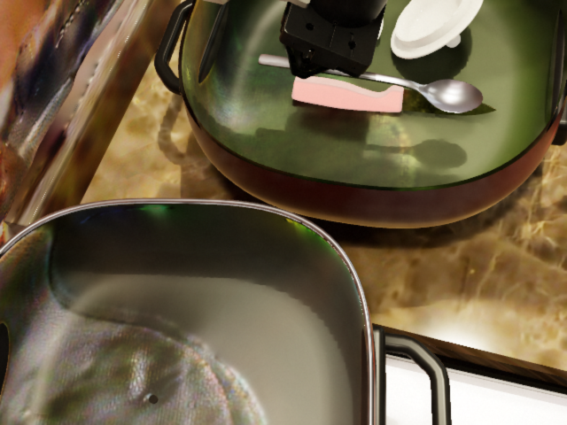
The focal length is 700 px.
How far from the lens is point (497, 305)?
23.35 inches

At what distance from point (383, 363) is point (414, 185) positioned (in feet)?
0.576

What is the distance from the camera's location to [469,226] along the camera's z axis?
632 millimetres

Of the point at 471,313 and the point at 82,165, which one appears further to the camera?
the point at 82,165

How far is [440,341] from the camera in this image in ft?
1.930

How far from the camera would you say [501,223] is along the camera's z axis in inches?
24.76

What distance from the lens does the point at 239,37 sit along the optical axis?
684mm

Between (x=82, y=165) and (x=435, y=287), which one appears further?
(x=82, y=165)

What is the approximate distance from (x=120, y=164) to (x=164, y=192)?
0.062 metres

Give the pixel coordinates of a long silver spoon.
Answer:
(465,99)

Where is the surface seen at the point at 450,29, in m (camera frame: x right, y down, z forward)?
(0.145, -0.159, 0.606)

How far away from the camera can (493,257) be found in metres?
0.615

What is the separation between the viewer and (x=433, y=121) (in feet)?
2.037

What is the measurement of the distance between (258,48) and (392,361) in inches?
12.81

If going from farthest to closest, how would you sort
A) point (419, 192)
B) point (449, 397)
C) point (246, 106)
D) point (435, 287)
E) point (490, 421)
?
point (246, 106)
point (435, 287)
point (490, 421)
point (419, 192)
point (449, 397)

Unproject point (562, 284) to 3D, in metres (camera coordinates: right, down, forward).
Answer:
(0.238, 0.062, 0.595)

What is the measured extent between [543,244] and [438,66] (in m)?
0.188

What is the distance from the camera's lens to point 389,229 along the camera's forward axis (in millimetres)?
640
